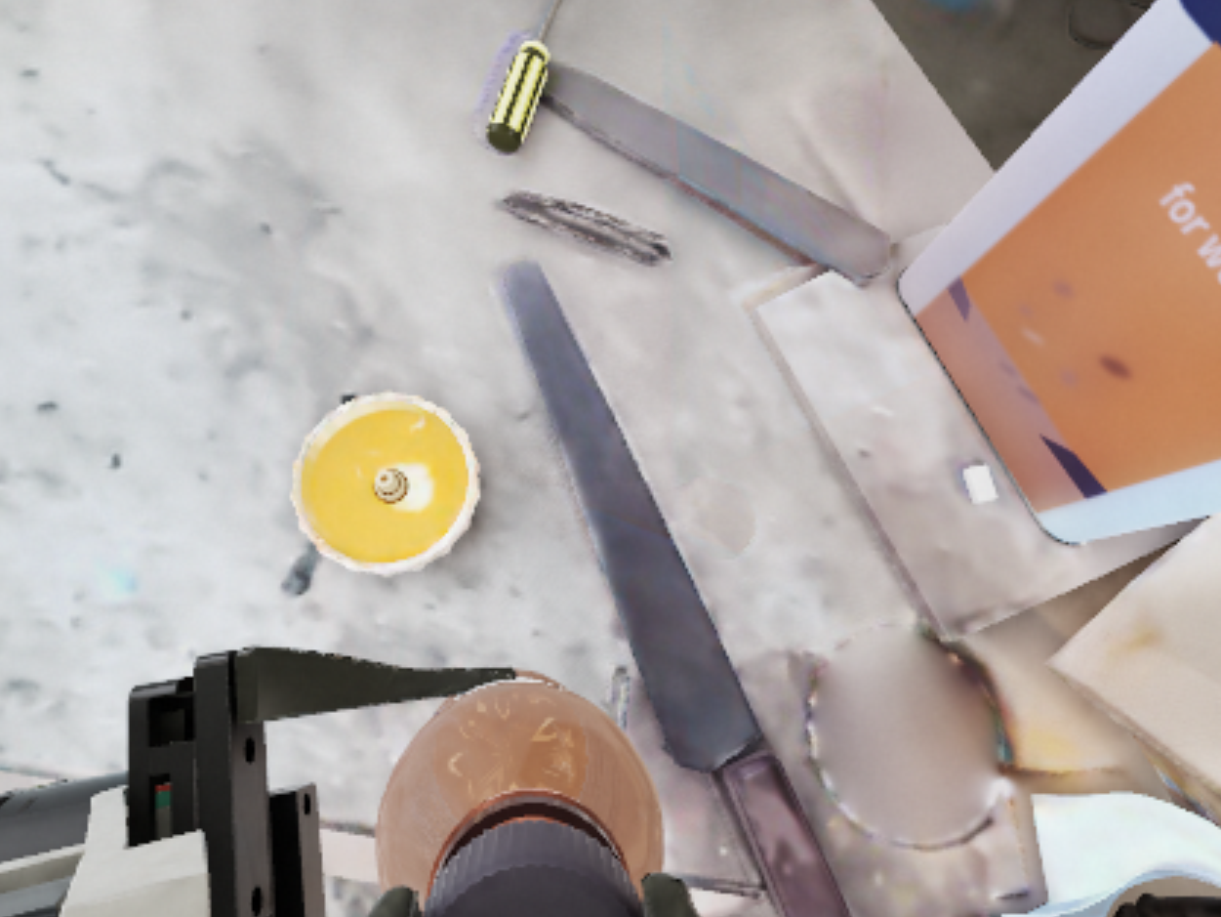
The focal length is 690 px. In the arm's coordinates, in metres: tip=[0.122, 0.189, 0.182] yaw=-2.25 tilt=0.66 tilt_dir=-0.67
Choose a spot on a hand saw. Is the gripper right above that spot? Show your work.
Hand saw: pixel (671, 637)
Where the gripper would land: (541, 726)
Gap right in the image: about 0.070 m
Gap up in the image: about 0.040 m
Image right, in the arm's axes = (cos(yaw), sin(yaw)) = (cos(-2.25), sin(-2.25)) = (-0.628, -0.778)
Image up, in the arm's axes = (-sin(yaw), cos(yaw)) = (0.778, -0.628)
Move = gap right * image right + gap up * image up = 0.070 * (-0.628, -0.778) + 0.040 * (0.778, -0.628) = (-0.013, -0.080) m
New position = tip + move = (0.122, 0.189) + (-0.013, -0.080) = (0.109, 0.109) m
Distance to move = sqrt((-0.013)^2 + (-0.080)^2) = 0.081 m
Lined up (within 0.02 m)? 0.081 >= 0.02, so no
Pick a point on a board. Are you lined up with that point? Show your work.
Board: pixel (929, 537)
Where the gripper would land: (541, 726)
Gap right in the image: about 0.215 m
Gap up in the image: about 0.086 m
Image right, in the arm's axes = (cos(yaw), sin(yaw)) = (cos(-2.25), sin(-2.25)) = (-0.628, -0.778)
Image up, in the arm's axes = (-sin(yaw), cos(yaw)) = (0.778, -0.628)
Move = gap right * image right + gap up * image up = 0.215 * (-0.628, -0.778) + 0.086 * (0.778, -0.628) = (-0.068, -0.221) m
New position = tip + move = (0.122, 0.189) + (-0.068, -0.221) = (0.054, -0.032) m
Distance to move = sqrt((-0.068)^2 + (-0.221)^2) = 0.231 m
Lined up (within 0.02 m)? 0.231 >= 0.02, so no
